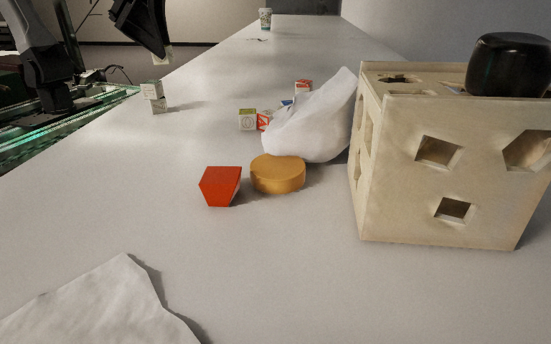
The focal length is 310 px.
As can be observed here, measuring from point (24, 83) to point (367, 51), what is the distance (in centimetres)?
116.6

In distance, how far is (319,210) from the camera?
337 mm

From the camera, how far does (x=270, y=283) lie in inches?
9.94

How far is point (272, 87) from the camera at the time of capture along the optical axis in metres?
0.774

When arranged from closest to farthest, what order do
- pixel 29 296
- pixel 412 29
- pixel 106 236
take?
pixel 29 296
pixel 106 236
pixel 412 29

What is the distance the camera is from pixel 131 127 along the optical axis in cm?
54.6

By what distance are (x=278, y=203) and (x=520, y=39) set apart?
25.4cm

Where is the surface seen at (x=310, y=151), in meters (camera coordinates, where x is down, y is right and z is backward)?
(-0.026, 0.045, -0.392)

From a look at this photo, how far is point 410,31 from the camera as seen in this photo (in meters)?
1.055

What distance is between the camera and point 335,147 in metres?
0.396

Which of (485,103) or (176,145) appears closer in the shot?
(485,103)

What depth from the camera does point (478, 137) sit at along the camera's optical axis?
0.758 feet

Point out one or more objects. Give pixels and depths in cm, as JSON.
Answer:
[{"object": "white bag", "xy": [323, 127], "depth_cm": 37.6}, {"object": "letter block", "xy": [169, 54], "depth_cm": 55.6}, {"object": "red block", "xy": [224, 183], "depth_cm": 32.5}, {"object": "wooden shape sorter box", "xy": [473, 185], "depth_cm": 25.2}, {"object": "orange yellow disc", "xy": [275, 170], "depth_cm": 37.0}]

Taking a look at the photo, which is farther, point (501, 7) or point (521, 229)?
point (501, 7)

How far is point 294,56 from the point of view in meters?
1.131

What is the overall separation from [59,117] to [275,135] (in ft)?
1.918

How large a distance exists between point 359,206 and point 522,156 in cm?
14.3

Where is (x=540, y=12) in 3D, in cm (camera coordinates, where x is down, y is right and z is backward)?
(-25.3, 41.9, -48.3)
